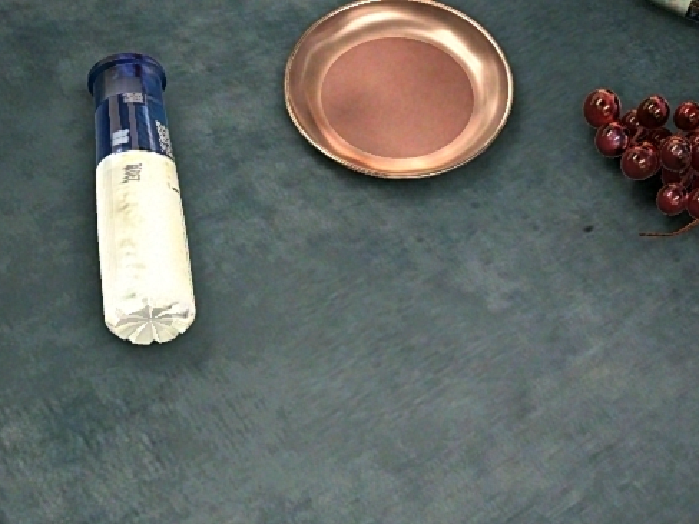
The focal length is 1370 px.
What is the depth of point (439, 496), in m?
0.719
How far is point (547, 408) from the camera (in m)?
0.744
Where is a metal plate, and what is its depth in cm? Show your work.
Location: (428, 108)
Opposite edges: (283, 89), (513, 89)
Size in the image = 513 - 283 = 230 px
Physical size ~ 13.9 cm
Distance from the camera = focal length * physical size / size in the image = 1370 * 13.9 / 230 = 82.8 cm
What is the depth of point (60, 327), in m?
0.765
